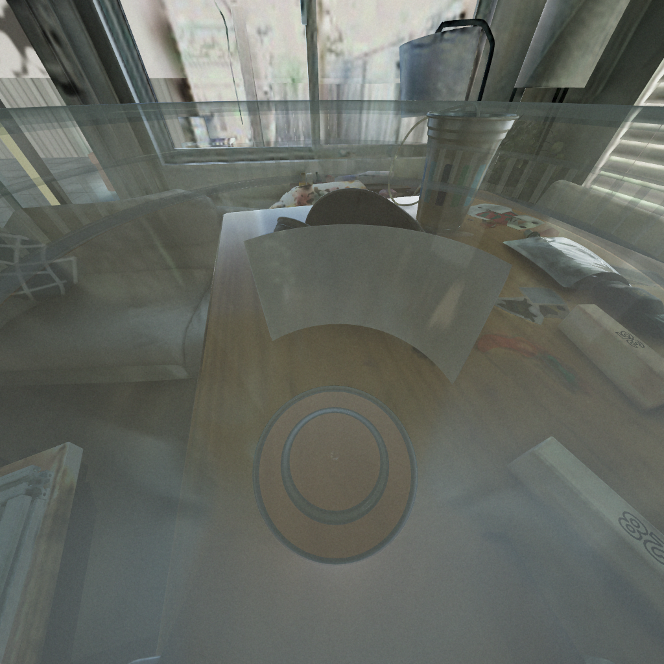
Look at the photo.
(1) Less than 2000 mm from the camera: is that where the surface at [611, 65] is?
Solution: Yes
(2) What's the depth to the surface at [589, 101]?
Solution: Roughly 1115 mm from the viewpoint.
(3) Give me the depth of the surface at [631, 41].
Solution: Roughly 962 mm from the viewpoint.
